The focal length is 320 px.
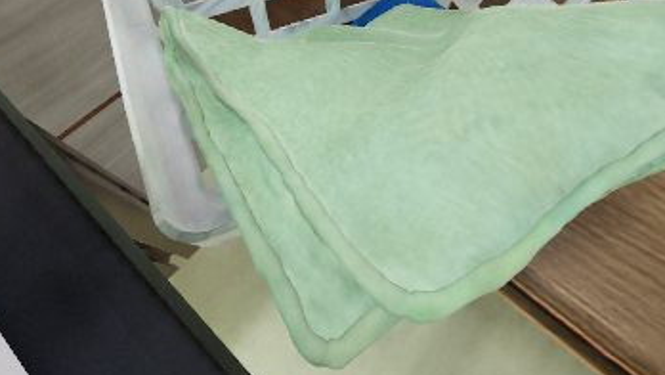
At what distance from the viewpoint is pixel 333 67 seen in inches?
2.38

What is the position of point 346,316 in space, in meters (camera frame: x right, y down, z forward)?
(0.001, 0.015, 0.037)

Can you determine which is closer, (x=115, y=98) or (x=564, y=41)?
(x=564, y=41)

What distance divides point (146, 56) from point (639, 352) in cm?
17.4

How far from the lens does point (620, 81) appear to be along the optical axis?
5.7 centimetres

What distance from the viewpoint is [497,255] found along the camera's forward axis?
0.041 m

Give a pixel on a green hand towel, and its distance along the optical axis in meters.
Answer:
(436, 171), 0.045 meters

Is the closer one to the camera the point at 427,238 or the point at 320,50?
the point at 427,238

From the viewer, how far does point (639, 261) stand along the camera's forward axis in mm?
123

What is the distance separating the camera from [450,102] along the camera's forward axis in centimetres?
5.1

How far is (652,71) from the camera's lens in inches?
2.32

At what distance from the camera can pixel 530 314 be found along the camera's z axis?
124mm

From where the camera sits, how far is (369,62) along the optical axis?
0.064 meters

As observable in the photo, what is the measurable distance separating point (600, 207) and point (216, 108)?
0.470ft

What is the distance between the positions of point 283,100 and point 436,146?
2.8cm

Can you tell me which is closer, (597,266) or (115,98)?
(597,266)

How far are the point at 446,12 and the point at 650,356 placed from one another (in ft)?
0.430

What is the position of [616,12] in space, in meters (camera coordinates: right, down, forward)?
(0.058, -0.036, 0.068)
